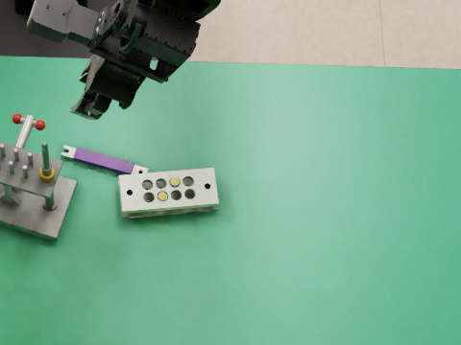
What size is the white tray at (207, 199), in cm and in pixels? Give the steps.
True size: about 14.9 cm
Edges: (120, 196), (216, 188)
Apparent size = sqrt((216 - 120)^2 + (196 - 188)^2) = 96 px
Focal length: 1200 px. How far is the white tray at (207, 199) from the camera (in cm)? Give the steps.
Distance = focal length * true size / apparent size = 1200 * 14.9 / 96 = 186.2 cm
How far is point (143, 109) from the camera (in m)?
1.92
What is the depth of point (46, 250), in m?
1.82
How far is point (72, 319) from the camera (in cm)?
178.1
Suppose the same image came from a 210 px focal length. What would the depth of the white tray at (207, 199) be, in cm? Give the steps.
Distance = focal length * true size / apparent size = 210 * 14.9 / 96 = 32.6 cm
